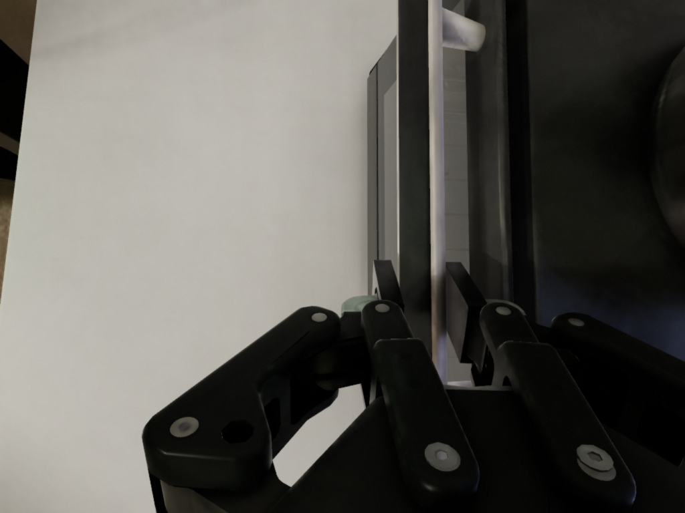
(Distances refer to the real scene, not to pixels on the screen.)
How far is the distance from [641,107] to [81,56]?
0.38 metres

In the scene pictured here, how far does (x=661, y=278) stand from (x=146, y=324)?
1.082 ft

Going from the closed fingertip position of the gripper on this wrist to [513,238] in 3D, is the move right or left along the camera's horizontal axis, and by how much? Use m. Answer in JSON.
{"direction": "right", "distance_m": 0.049}

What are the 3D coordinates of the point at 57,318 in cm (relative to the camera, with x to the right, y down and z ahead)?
(-21.6, 4.7, 32.5)

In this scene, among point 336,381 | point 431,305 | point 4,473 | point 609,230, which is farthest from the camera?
point 4,473

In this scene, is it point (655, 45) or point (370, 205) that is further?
point (370, 205)

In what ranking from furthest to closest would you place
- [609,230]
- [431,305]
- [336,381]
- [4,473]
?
[4,473] > [609,230] > [431,305] > [336,381]

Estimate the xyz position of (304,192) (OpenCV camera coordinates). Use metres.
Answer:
(-0.033, -0.055, 0.365)

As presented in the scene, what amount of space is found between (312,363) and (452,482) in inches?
2.25

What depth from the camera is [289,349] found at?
0.10 m

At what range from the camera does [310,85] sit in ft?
1.22

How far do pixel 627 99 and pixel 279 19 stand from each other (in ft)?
0.96

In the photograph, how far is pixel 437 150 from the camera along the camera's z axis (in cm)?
16.2

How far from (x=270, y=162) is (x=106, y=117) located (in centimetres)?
13.2

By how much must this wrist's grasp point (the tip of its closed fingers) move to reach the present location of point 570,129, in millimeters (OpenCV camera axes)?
(66, -63, 7)

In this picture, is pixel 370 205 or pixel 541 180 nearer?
pixel 541 180

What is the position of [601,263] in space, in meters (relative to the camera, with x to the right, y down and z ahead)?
(0.106, 0.003, 0.176)

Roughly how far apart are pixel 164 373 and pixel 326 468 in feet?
0.98

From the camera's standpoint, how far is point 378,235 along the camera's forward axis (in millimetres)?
320

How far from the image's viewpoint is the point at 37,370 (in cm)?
32.1

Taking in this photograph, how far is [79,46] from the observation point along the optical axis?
341 mm

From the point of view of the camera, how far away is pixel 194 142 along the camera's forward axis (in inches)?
13.85

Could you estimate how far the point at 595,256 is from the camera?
0.18 m

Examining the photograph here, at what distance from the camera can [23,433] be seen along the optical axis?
1.039 feet

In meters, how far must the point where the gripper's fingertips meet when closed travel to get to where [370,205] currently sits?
0.18

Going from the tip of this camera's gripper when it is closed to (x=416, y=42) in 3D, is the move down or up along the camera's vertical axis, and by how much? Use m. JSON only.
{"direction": "up", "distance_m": 0.097}

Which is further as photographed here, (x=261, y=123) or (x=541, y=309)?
(x=261, y=123)
